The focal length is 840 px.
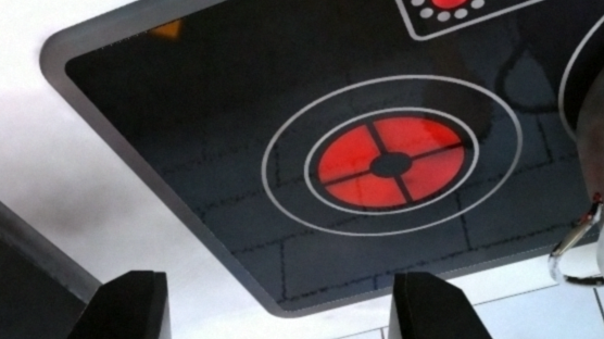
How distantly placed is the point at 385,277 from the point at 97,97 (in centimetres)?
15.8

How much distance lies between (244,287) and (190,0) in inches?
6.31

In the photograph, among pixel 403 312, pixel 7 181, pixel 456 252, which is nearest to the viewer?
pixel 403 312

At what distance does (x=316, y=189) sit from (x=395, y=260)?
0.063m

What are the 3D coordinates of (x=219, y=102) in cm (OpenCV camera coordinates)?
(-2.6, -2.1, 26.3)

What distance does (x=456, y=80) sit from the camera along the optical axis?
26.4 cm

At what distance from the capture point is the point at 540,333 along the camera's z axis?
377 millimetres

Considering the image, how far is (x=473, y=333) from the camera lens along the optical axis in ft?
0.448

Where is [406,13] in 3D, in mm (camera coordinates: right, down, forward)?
(30, -44, 240)

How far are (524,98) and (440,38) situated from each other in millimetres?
43

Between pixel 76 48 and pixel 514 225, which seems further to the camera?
pixel 514 225

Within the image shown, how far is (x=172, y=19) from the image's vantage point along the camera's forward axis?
233 mm

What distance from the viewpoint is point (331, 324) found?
1.310 feet

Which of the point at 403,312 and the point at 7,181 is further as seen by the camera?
the point at 7,181

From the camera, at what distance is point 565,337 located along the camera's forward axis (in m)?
0.371

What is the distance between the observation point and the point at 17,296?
16.24 inches

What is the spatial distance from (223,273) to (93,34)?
0.479 ft

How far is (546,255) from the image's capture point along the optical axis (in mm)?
364

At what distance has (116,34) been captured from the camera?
0.774ft

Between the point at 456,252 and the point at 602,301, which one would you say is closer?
the point at 456,252

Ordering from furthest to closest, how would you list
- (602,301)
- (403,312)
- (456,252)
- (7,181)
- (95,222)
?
(602,301), (456,252), (95,222), (7,181), (403,312)

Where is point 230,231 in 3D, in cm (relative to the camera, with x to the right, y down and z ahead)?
(-2.7, 2.4, 32.2)
